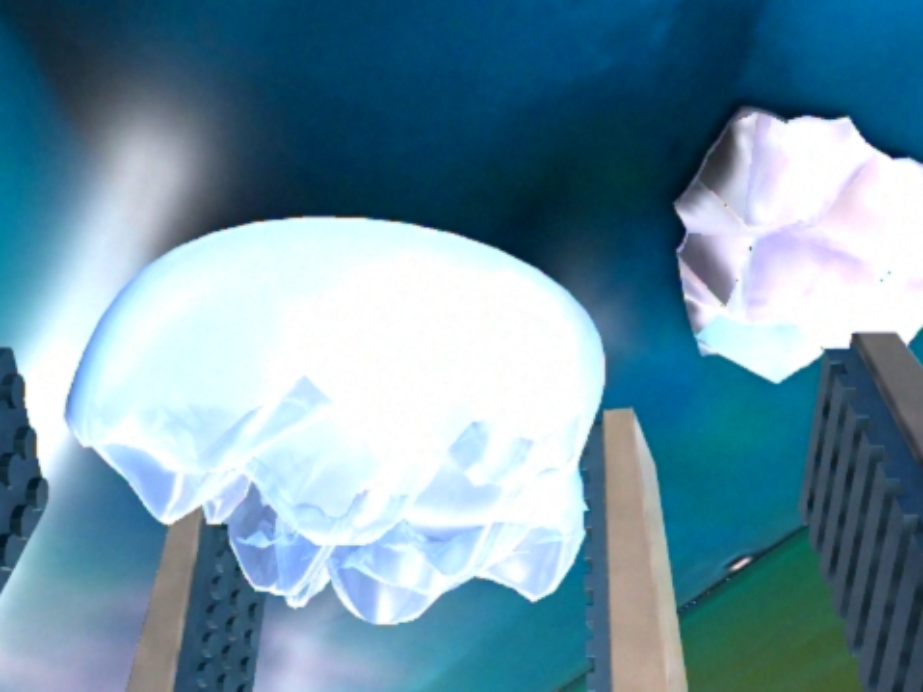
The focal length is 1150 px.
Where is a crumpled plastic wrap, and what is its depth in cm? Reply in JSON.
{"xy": [380, 351], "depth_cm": 12.5}
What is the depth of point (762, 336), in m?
0.227
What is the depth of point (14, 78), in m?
0.202
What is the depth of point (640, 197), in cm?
21.9
